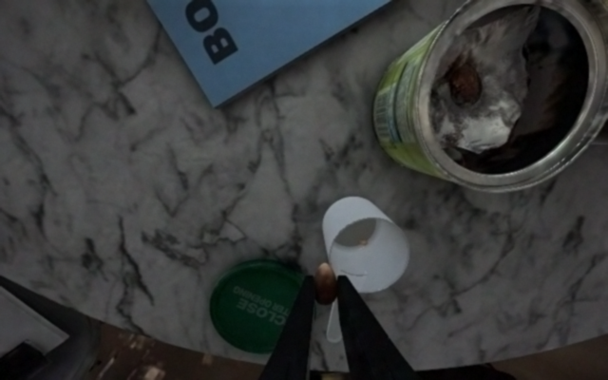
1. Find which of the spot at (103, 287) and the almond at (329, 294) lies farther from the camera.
the spot at (103, 287)
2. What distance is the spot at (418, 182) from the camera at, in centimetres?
16.9 centimetres
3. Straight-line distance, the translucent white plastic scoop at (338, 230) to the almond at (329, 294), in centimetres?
3.3 centimetres
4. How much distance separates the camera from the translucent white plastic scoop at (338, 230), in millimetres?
127 millimetres
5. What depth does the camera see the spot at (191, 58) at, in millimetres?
139 millimetres
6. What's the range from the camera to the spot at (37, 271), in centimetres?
18.3 centimetres
